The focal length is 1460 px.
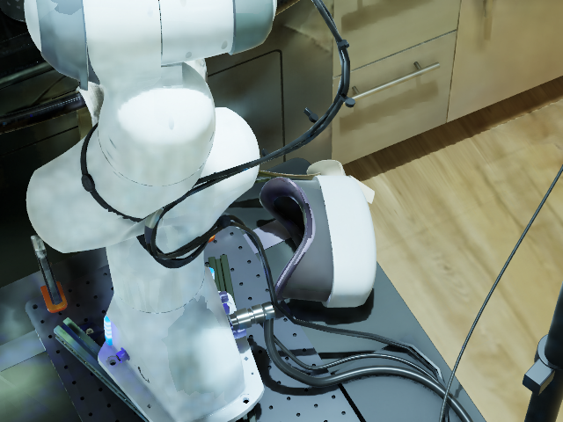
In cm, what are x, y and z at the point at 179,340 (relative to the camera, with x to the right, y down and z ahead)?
(-12.0, 15.3, 172.1)

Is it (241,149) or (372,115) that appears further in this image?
(372,115)

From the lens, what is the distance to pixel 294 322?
5.953ft

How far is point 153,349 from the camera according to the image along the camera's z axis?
5.657ft

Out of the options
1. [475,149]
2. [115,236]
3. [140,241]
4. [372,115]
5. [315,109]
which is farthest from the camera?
[475,149]

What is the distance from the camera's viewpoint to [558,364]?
1410mm

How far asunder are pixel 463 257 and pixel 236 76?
798mm

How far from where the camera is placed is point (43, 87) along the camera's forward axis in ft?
6.859

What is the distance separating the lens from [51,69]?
206.8cm

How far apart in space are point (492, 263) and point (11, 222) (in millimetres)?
1013

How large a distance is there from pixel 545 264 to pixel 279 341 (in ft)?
3.764

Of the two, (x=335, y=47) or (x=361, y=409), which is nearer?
(x=361, y=409)

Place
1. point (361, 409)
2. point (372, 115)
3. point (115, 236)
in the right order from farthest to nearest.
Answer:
1. point (372, 115)
2. point (361, 409)
3. point (115, 236)

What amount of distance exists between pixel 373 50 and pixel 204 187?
3.841ft

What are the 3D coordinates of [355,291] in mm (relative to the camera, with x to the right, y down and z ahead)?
(95, 103, 1858)

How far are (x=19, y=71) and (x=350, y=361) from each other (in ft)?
2.040

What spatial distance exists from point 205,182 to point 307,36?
79.2 centimetres

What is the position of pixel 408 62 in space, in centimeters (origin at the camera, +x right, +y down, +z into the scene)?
(23.3, -27.2, 267.2)

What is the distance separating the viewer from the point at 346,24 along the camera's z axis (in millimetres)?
2497

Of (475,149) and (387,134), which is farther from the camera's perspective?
(475,149)

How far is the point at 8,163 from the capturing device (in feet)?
7.183

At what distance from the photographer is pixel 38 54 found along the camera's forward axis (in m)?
2.029

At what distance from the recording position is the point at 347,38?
8.302ft
